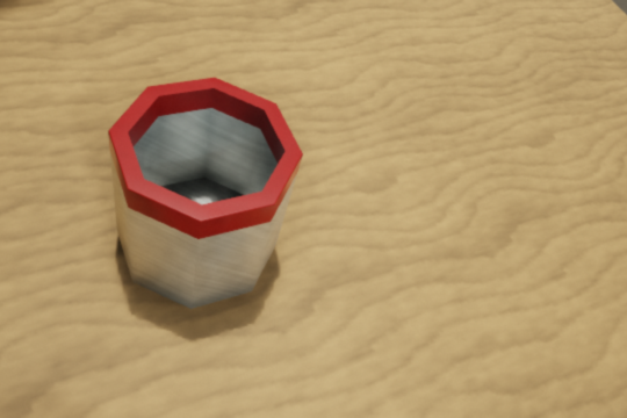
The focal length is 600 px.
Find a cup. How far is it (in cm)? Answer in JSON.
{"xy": [231, 194], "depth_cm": 15.2}
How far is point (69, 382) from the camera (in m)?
0.122
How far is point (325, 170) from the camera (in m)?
0.170
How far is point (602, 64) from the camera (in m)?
0.230
